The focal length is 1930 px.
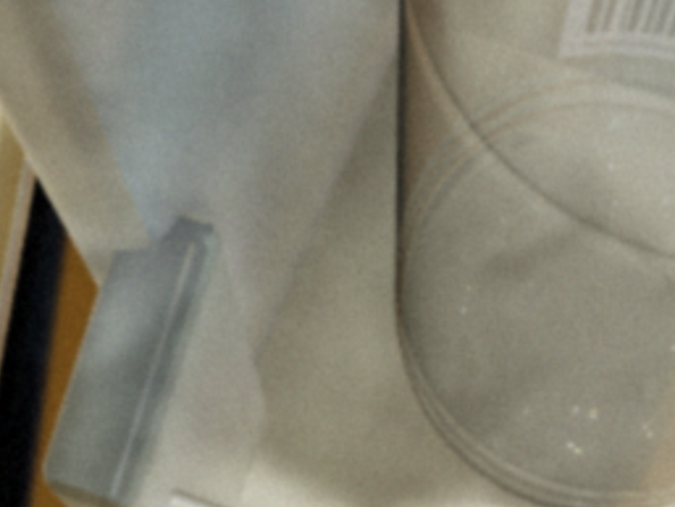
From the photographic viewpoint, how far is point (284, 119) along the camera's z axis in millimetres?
238

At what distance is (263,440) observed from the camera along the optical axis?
0.950ft

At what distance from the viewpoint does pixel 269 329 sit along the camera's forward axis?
28.9cm

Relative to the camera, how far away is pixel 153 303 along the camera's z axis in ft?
0.656

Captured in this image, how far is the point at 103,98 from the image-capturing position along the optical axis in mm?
160

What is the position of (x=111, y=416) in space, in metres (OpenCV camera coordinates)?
(-0.023, 0.017, 0.201)

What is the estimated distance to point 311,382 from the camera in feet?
0.957

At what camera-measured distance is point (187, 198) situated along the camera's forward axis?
201mm

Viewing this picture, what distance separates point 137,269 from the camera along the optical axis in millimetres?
200

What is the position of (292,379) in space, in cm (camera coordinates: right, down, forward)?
(-0.7, 1.9, 29.2)

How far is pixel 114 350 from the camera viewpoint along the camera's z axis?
0.659 feet

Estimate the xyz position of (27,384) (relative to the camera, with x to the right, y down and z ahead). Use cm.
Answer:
(-6.6, 2.8, 41.5)
